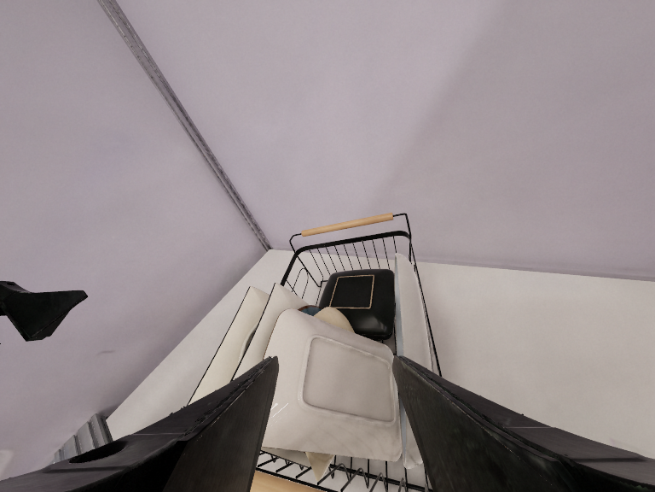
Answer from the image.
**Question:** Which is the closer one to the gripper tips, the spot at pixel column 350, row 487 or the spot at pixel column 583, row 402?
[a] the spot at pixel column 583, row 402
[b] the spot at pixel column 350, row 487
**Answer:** b

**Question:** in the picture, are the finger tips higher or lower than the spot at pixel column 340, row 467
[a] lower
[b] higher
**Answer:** b

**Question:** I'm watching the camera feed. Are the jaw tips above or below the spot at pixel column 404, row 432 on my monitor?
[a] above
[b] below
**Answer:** a

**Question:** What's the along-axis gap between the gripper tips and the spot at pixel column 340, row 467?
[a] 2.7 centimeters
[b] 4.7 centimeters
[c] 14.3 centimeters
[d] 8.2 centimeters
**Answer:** b

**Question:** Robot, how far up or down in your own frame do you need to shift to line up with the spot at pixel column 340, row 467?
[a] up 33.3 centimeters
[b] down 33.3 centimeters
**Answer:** b

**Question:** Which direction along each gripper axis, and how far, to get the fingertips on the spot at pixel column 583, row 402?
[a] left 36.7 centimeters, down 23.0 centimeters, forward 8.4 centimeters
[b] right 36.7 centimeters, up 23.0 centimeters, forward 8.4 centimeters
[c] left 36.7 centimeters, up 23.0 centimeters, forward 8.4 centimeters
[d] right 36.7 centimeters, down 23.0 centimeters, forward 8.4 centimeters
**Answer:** d

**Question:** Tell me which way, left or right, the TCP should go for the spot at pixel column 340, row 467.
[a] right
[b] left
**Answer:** a

